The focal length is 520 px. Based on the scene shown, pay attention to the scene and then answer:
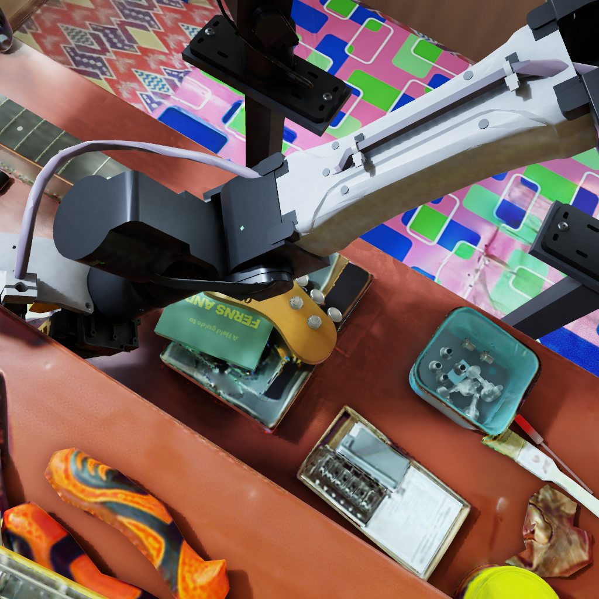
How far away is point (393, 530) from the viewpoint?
0.498 metres

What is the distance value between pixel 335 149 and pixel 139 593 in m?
0.261

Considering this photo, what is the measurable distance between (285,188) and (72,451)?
0.199 m

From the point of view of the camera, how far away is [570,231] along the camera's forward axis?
0.612 metres

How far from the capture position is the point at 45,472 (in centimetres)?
24.2

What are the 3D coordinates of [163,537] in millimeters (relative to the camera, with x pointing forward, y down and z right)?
(233, 108, -61)

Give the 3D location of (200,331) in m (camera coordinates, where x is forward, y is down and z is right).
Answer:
(0.510, 0.032, -0.097)

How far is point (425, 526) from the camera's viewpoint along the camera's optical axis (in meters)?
0.502

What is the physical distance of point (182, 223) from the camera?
0.345 meters

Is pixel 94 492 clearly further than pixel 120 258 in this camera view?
No

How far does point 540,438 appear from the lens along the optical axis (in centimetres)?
54.1

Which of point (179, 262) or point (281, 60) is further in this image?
point (281, 60)

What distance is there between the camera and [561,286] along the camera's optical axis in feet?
2.337

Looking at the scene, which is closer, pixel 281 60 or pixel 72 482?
pixel 72 482

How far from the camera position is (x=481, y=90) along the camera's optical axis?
266 millimetres

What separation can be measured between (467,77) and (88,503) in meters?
0.289

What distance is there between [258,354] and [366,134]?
10.24 inches
